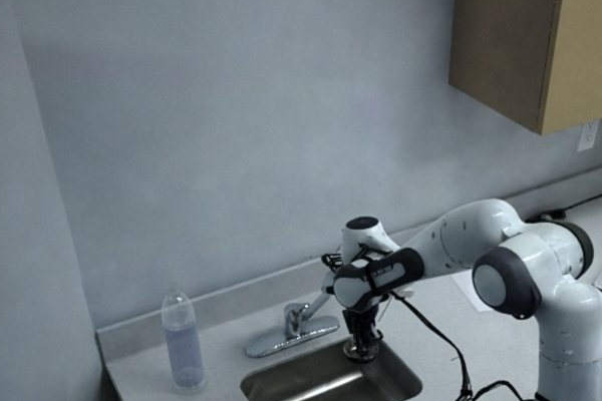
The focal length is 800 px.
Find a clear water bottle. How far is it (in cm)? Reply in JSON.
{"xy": [183, 341], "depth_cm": 175.9}
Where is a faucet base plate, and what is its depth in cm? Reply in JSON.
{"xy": [270, 346], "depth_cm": 196.5}
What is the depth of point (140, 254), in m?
1.842
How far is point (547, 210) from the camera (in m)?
2.446
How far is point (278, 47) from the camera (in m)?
1.729
